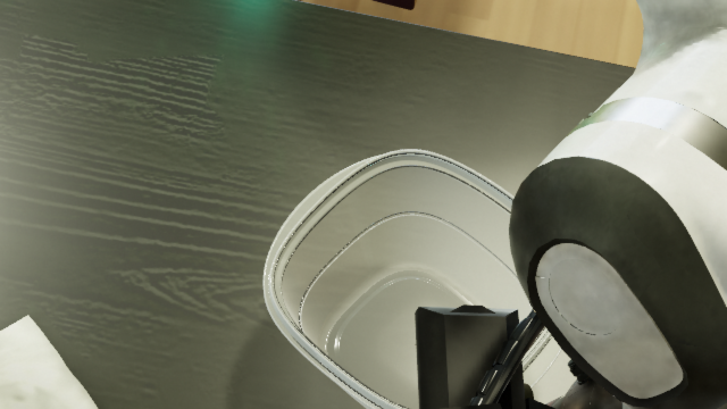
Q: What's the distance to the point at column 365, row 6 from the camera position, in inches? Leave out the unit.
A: 77.3
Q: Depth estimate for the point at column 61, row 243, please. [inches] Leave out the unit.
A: 37.8
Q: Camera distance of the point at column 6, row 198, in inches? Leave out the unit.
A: 38.4
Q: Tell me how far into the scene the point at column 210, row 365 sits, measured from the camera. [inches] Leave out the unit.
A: 36.3
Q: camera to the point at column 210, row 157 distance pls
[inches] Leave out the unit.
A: 39.4
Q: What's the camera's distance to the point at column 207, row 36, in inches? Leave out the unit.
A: 41.4
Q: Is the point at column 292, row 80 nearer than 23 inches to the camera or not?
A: no
